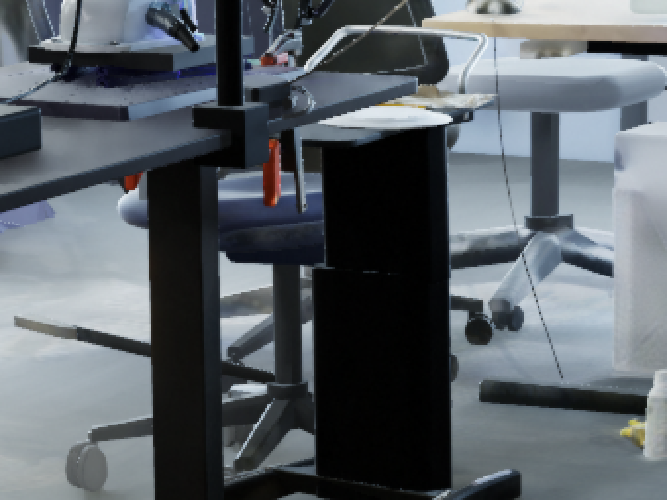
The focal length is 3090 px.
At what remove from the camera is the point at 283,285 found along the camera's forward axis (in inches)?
202.23

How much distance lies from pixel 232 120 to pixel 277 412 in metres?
1.575

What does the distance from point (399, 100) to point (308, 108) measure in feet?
2.986

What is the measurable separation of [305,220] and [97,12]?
1118mm

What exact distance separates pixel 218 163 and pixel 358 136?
675 millimetres

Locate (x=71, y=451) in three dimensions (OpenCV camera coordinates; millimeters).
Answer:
(-443, 342, 5211)

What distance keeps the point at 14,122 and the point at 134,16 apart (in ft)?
1.757

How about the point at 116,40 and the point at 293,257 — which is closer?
the point at 116,40

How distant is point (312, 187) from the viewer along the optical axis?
5177mm

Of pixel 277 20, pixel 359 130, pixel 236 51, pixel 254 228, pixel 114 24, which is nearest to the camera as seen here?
pixel 236 51

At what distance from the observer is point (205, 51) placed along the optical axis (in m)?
3.915

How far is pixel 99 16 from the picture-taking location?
3.906 metres

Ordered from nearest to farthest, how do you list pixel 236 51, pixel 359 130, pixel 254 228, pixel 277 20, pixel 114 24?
1. pixel 236 51
2. pixel 114 24
3. pixel 359 130
4. pixel 254 228
5. pixel 277 20

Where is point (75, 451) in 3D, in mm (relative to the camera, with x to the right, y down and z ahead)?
(-435, 341, 5199)

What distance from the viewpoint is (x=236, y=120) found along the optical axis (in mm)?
3603

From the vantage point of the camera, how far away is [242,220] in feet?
16.111

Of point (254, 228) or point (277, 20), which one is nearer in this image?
point (254, 228)

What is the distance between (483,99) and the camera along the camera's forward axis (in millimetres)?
4627

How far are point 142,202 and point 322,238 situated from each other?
11.79 inches

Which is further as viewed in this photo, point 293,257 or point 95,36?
point 293,257

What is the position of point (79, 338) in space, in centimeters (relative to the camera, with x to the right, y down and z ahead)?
(-43.3, 15.1, 525.7)

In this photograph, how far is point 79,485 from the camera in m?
5.223

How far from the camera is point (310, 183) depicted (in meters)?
5.212
